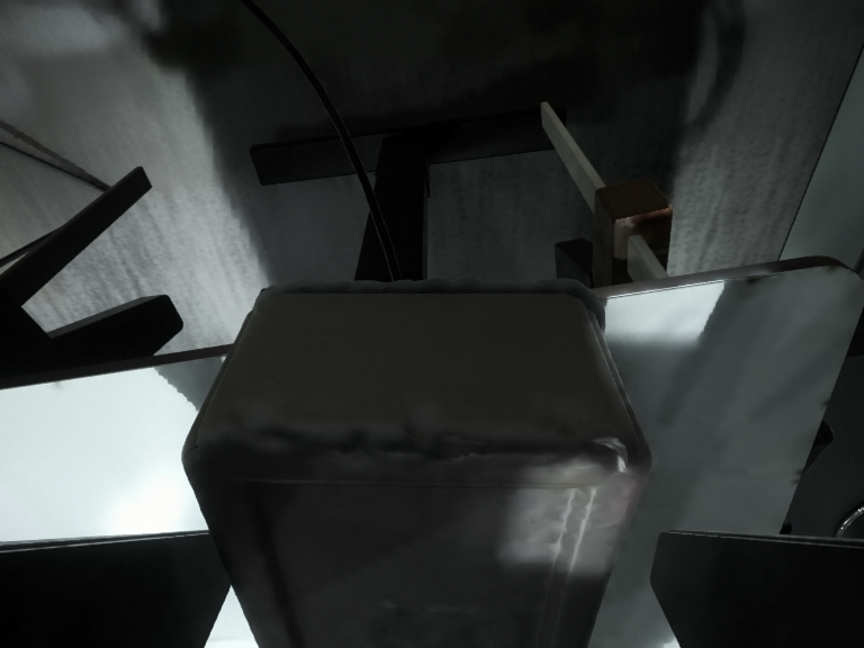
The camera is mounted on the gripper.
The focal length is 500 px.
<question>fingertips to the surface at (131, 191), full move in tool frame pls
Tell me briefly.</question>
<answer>18.8 cm to the left, 3.1 cm up and 25.3 cm forward, relative to the hand.</answer>
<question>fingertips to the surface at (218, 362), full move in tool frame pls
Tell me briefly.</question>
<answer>3.6 cm to the left, 3.3 cm up and 0.7 cm forward, relative to the hand.</answer>
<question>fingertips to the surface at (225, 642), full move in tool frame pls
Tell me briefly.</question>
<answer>5.8 cm to the left, 6.2 cm down and 2.9 cm forward, relative to the hand.</answer>
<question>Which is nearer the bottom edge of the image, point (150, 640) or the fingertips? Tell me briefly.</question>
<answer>Point (150, 640) is closer to the bottom edge than the fingertips.</answer>
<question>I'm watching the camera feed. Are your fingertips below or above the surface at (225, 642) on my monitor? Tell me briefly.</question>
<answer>In the photo, the fingertips are above the surface at (225, 642).</answer>
